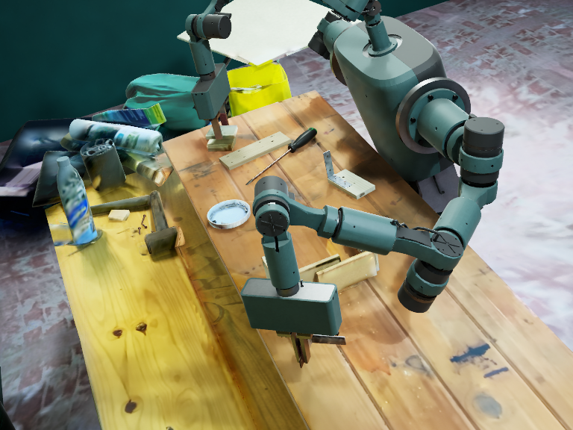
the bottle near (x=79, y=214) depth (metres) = 2.1
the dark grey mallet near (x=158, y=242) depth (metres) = 2.1
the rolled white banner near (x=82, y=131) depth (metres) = 2.5
